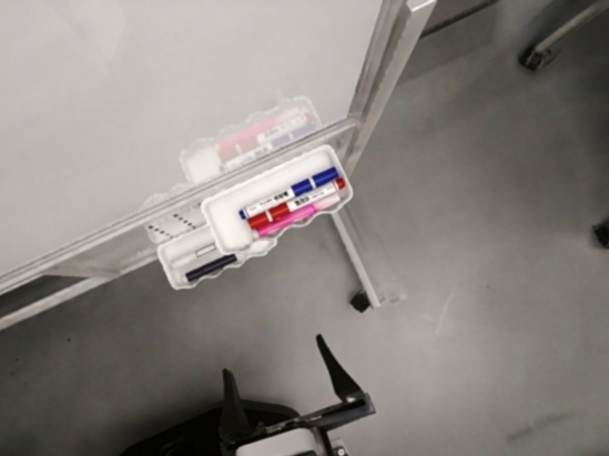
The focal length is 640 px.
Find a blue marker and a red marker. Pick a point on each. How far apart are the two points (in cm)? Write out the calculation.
Blue marker: at (275, 198), depth ≈ 88.7 cm
Red marker: at (337, 183), depth ≈ 87.9 cm
Gap in the image plane ≈ 8.6 cm
Depth gap = 88.7 - 87.9 = 0.8 cm
Straight-line distance = √(gap in the image plane² + depth gap²) = √(8.6² + 0.8²) = 8.6 cm
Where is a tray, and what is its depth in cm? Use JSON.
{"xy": [179, 244], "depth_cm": 113.1}
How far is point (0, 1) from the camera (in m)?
0.263
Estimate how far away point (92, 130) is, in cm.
44.5
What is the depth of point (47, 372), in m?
1.590
